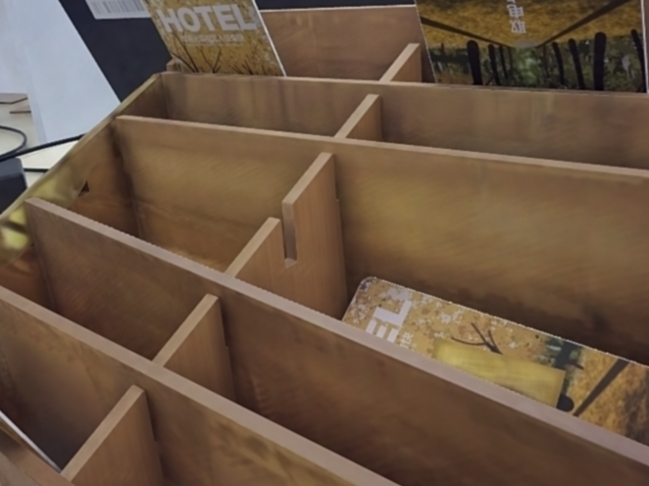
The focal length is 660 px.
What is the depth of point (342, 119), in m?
0.20
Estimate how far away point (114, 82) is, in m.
0.52
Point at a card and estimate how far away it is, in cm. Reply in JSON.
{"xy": [510, 4], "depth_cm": 15.7}
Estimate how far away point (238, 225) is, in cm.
21.6
